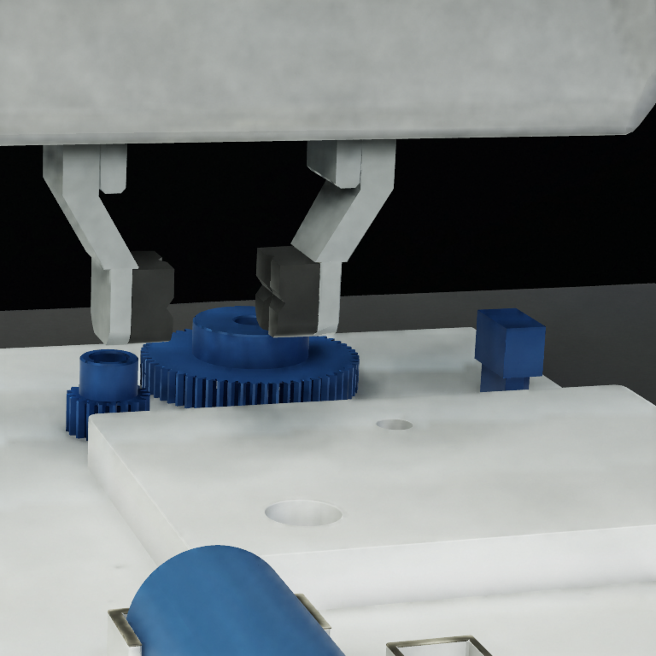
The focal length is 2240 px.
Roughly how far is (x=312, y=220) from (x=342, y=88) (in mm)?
41

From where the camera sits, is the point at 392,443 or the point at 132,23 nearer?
the point at 132,23

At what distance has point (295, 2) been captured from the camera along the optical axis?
470 mm

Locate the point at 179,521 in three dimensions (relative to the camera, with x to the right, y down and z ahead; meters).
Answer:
(-0.033, 0.043, 0.492)

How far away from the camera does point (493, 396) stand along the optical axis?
0.60 m

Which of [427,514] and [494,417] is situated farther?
[494,417]

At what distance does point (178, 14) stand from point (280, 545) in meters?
0.12

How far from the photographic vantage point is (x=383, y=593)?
1.594 ft

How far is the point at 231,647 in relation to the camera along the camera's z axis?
38.3 centimetres

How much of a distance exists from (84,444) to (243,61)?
153 millimetres

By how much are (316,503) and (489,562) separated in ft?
0.14

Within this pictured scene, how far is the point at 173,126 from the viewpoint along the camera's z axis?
0.47m

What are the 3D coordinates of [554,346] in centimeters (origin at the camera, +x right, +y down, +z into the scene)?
(7.4, 0.6, 72.8)

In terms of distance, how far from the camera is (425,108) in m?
0.48

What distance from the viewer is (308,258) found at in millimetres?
501

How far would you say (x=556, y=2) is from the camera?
0.49m

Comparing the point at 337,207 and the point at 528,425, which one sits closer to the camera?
the point at 337,207

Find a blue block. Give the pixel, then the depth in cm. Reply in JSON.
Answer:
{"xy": [509, 354], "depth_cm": 62.3}
